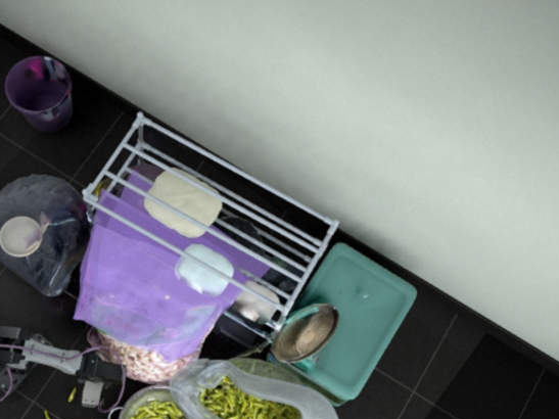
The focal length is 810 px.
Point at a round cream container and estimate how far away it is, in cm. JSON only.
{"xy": [19, 243], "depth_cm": 242.2}
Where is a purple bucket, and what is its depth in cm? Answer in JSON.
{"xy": [33, 97], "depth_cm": 279.8}
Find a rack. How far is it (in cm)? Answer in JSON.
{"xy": [265, 341], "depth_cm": 247.1}
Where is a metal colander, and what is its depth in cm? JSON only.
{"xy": [130, 407], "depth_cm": 248.7}
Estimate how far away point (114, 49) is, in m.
2.410
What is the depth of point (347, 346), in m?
2.367
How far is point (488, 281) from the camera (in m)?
2.338
